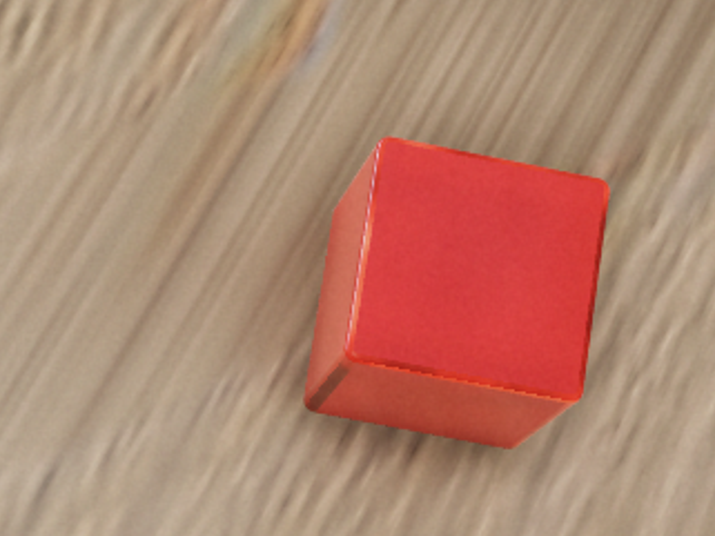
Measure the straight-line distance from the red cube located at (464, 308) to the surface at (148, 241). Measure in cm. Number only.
4.8
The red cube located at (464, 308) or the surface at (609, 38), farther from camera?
surface at (609, 38)
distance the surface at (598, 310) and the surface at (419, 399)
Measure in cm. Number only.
3.9
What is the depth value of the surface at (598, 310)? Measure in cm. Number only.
30.9
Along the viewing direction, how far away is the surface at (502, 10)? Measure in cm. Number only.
31.9
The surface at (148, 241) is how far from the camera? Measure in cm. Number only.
29.9
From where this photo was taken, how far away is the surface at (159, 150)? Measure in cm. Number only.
30.3
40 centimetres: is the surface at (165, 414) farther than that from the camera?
no
